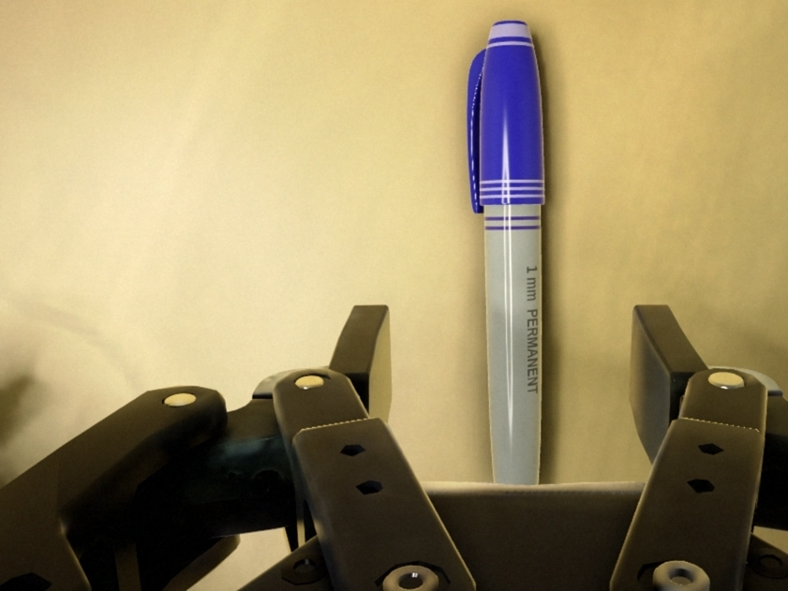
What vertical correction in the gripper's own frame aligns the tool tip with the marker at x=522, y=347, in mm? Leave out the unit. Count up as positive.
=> -22
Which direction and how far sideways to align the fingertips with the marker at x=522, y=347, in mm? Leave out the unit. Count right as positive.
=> +6
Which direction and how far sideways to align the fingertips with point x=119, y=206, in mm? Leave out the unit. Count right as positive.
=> -111
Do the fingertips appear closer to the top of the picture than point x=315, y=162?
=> no
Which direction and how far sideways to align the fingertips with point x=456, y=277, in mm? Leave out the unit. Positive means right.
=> -13
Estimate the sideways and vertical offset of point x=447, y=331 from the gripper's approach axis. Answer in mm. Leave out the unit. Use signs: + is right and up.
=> (-16, -23)
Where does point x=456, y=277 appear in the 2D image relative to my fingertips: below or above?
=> above
